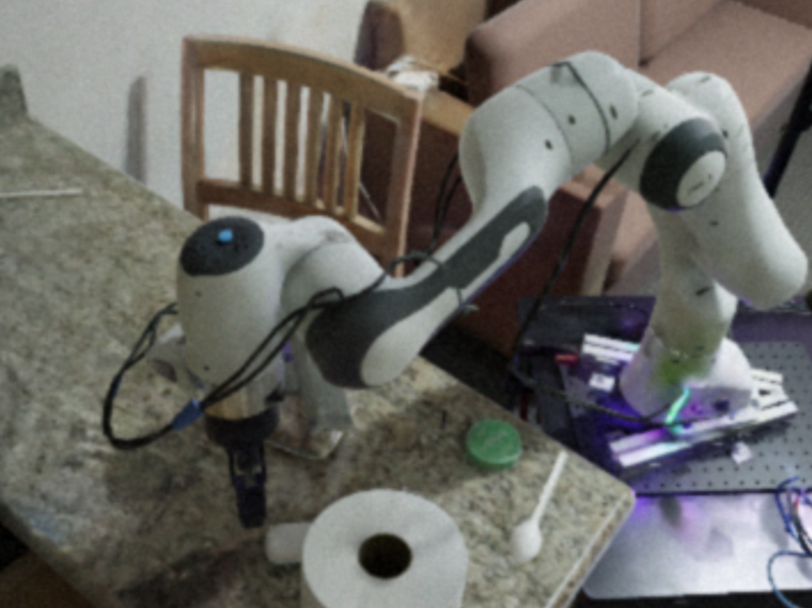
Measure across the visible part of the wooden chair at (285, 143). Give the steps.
Actual size ≈ 47.3 cm
Edge pixels: (181, 115), (412, 177)
Apparent size = √((412 - 181)² + (177 - 115)²) = 239 px
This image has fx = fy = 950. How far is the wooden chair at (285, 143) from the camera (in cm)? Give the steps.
Distance from the camera = focal length × actual size / apparent size = 950 × 47.3 / 239 = 188.0 cm
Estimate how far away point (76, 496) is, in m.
1.099
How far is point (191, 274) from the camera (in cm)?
77.4
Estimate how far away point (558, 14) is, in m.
2.391
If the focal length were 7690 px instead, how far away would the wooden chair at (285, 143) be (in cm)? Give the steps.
Distance from the camera = focal length × actual size / apparent size = 7690 × 47.3 / 239 = 1521.9 cm
